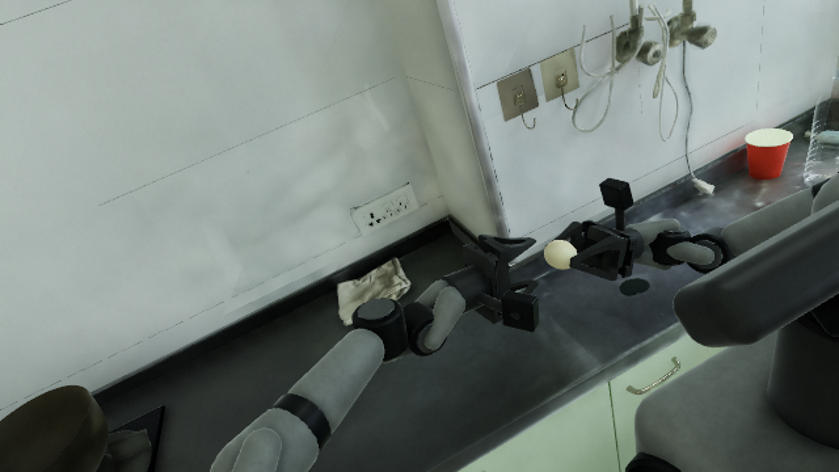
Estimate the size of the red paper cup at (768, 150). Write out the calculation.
Physical size ≈ 10.7 cm
Opposite edges: (768, 128), (768, 179)
Size in pixels = 179 - 128 = 51 px
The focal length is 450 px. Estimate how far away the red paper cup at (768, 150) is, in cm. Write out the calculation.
Depth = focal length × physical size / size in pixels = 450 × 10.7 / 51 = 94.4 cm
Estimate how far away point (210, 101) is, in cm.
83.0
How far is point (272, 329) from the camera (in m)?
1.026
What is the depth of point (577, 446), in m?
0.777
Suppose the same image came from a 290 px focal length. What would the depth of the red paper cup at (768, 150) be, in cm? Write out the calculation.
Depth = focal length × physical size / size in pixels = 290 × 10.7 / 51 = 60.8 cm
